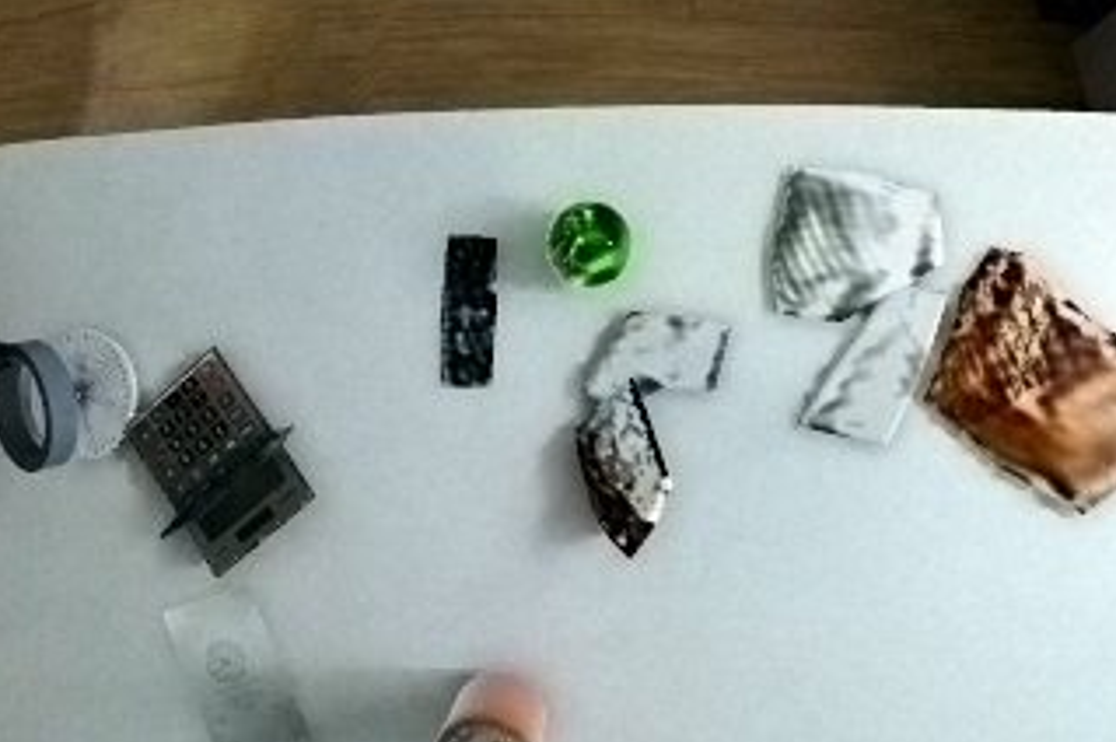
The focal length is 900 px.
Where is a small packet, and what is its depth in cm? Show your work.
Pixel: (638, 474)
Edge pixels: (601, 406), (645, 538)
Size in the image = sqrt((645 - 601)^2 + (538 - 406)^2) = 139 px
True size ≈ 9.8 cm
Distance from the camera = focal length * true size / size in the image = 900 * 9.8 / 139 = 63.5 cm
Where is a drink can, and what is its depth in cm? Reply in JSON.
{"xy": [491, 712], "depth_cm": 51.5}
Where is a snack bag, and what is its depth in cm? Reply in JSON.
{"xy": [1037, 358], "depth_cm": 63.2}
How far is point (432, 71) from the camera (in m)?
1.442
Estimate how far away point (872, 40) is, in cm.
145.6
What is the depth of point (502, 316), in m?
0.649
